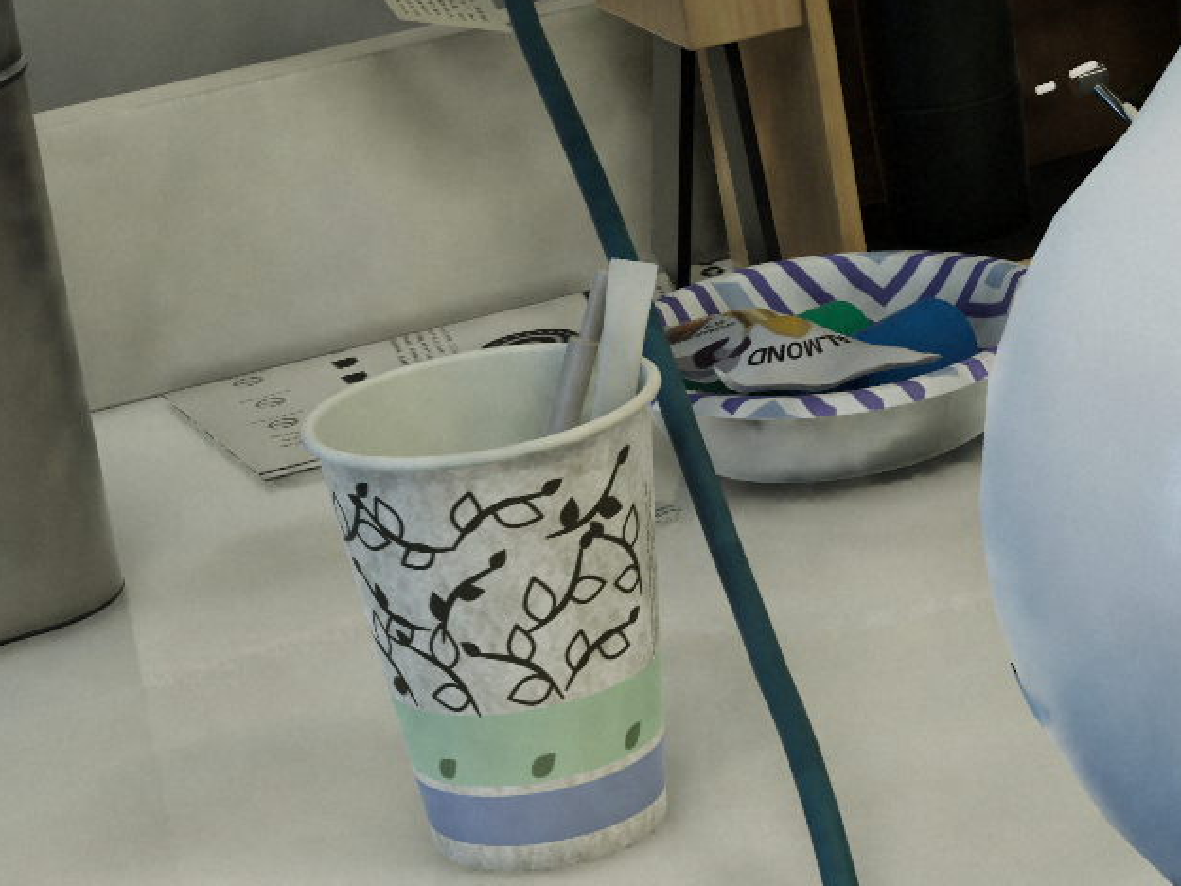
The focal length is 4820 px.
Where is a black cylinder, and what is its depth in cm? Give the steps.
Location: (962, 175)
Endpoints: (868, 116), (1021, 96)
Span in the image = √((1021 - 868)² + (116 - 96)²) = 154 px
True span ≈ 5.2 cm
Distance = focal length × true span / span in the image = 4820 × 5.2 / 154 = 162.8 cm
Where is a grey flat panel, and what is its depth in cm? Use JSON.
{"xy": [667, 237], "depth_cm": 165.1}
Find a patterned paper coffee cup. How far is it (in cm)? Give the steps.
Location: (536, 680)
Endpoints: (479, 350), (487, 868)
Span in the image = √((487 - 479)² + (868 - 350)²) = 518 px
True span ≈ 13.3 cm
Distance = focal length × true span / span in the image = 4820 × 13.3 / 518 = 123.8 cm
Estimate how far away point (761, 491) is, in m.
1.444
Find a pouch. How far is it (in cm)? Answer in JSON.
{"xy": [803, 347], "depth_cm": 142.6}
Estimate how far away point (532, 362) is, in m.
1.221
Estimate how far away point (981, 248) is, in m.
1.615
